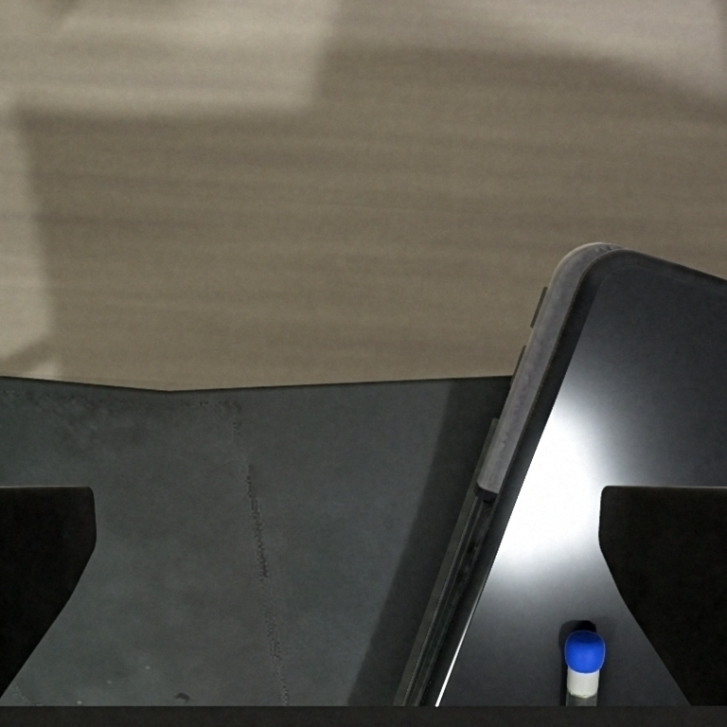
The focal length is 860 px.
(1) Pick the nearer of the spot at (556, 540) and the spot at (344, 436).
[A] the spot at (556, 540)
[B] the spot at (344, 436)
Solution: A
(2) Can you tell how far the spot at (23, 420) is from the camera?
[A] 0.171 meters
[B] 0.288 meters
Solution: B
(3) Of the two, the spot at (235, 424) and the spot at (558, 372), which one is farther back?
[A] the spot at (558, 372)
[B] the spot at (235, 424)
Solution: B
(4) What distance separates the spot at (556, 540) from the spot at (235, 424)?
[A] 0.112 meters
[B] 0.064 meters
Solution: A
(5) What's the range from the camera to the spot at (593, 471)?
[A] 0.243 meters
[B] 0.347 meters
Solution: A
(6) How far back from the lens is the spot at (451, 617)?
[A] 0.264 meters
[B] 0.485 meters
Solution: A
